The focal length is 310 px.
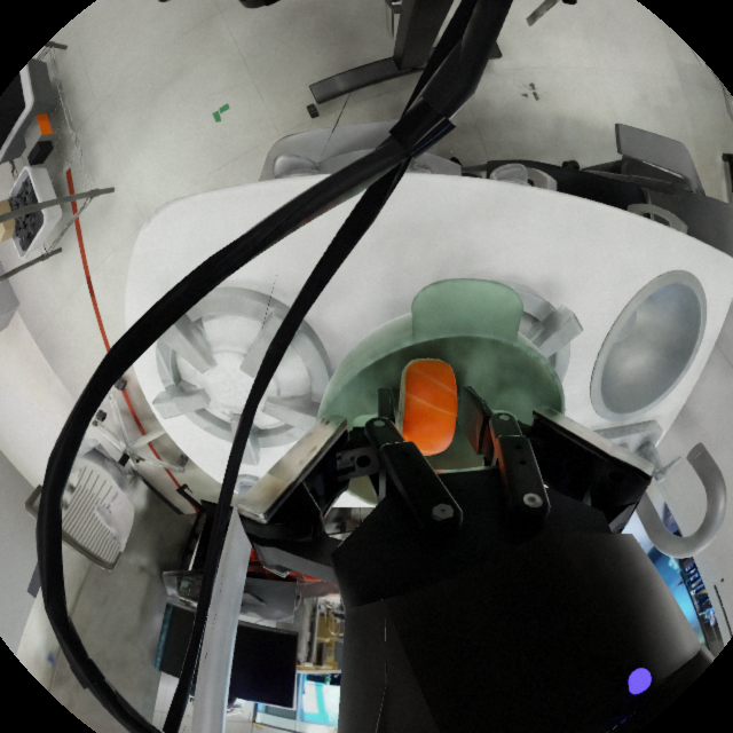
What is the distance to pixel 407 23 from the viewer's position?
0.358 meters

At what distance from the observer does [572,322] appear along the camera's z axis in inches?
6.23

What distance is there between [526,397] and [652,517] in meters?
0.217

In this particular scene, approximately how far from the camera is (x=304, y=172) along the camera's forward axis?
16.9 centimetres

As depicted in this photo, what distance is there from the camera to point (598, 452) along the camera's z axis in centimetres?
9.0

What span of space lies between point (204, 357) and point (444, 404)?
142mm

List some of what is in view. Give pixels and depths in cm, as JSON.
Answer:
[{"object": "tap spout", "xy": [649, 513], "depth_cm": 18.4}, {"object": "salmon sushi toy", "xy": [418, 418], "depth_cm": 14.4}, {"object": "sink basin", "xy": [660, 308], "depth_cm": 22.2}]

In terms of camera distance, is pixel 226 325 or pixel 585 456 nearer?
pixel 585 456

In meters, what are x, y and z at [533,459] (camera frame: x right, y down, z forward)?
(0.054, 0.030, 0.088)

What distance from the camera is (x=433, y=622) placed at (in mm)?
35

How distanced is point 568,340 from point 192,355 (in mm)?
231

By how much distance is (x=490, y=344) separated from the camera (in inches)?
6.17

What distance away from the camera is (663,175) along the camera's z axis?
20.96 inches

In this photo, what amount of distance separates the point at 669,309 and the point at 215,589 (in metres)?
0.500

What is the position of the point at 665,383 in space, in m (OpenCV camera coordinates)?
(0.324, 0.018, 0.229)

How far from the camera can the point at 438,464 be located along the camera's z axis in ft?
0.624

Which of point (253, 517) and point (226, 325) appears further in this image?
point (226, 325)

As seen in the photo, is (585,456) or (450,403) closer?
(585,456)
